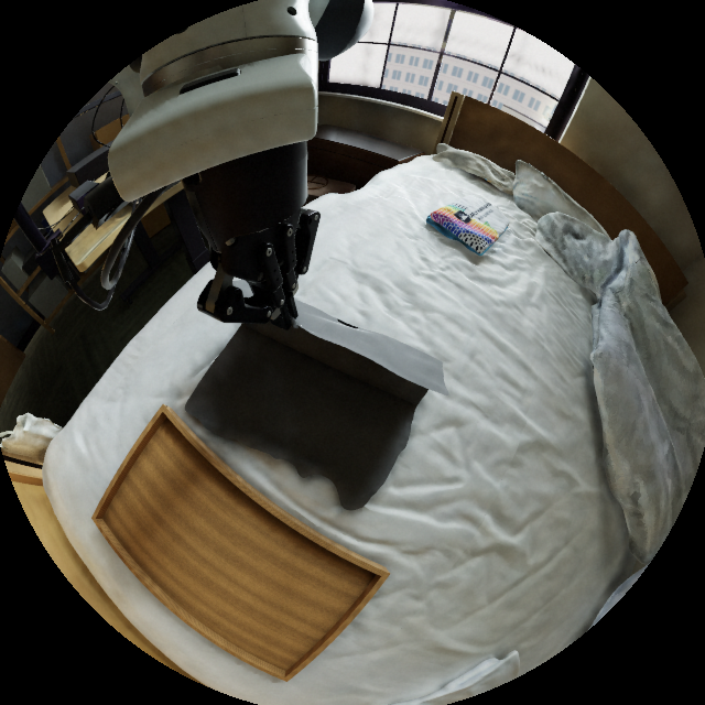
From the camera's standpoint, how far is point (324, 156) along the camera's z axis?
1027mm

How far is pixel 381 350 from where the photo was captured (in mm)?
263

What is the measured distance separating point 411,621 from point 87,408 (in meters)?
0.629

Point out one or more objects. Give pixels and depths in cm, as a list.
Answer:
- wooden tray wall (321, 539): 23.2 cm

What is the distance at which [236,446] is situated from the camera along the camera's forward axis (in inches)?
11.75

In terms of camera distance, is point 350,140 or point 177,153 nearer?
point 177,153

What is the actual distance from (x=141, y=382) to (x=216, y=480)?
0.209m

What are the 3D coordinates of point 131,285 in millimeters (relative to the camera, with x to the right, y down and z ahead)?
(-1309, -395, 1046)

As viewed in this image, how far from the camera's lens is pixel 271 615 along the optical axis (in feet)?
0.596

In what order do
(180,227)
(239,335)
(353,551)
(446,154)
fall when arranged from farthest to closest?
(446,154) > (180,227) > (239,335) > (353,551)

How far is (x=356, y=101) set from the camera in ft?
3.218

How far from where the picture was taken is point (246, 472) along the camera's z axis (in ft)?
0.909

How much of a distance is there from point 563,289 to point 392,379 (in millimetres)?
678

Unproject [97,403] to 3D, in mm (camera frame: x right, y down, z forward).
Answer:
(-455, 91, 276)

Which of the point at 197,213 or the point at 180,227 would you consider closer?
the point at 197,213

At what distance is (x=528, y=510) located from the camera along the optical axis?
0.286 m

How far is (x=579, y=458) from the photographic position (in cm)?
33.9

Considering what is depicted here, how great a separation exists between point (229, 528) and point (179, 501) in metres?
0.079
